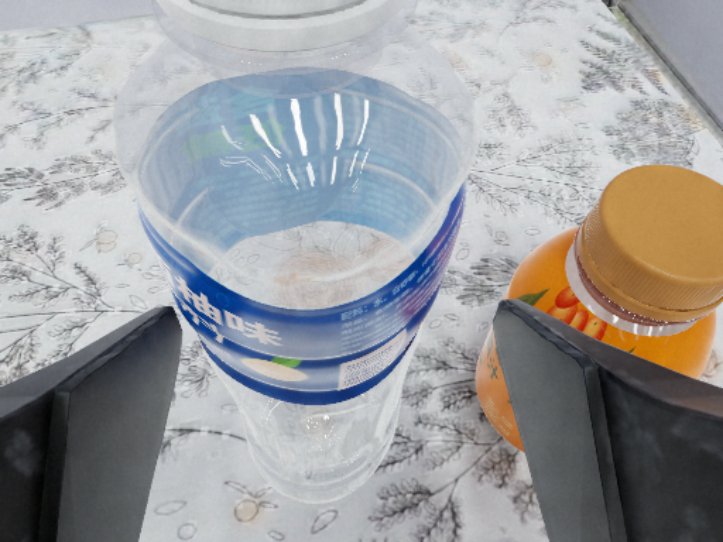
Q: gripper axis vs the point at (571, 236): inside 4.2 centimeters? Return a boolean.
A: false
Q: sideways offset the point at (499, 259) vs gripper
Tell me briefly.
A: 7.9 centimeters right, roughly.
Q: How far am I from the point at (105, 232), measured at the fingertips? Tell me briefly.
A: Something like 18.8 centimeters.
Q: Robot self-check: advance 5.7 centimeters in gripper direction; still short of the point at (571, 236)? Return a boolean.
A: false
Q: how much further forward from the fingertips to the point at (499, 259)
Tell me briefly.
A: 8.8 centimeters along the approach axis.
